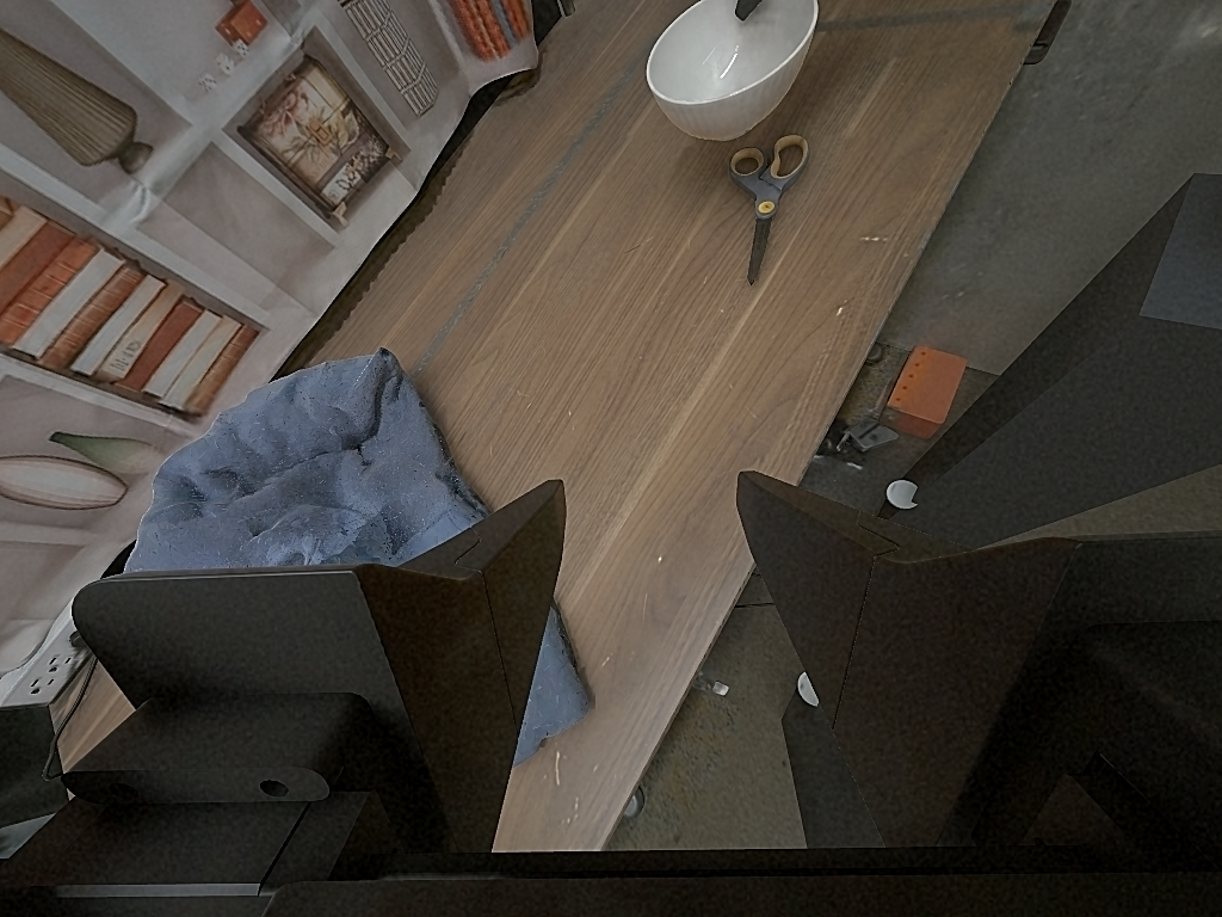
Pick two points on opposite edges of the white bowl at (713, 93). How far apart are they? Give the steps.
Real span ~ 13.3 cm
Opposite edges: (646, 70), (799, 70)
Span in pixels = 799 - 646 = 153 px
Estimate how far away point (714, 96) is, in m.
0.405
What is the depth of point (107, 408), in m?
0.459
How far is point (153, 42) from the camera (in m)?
0.411
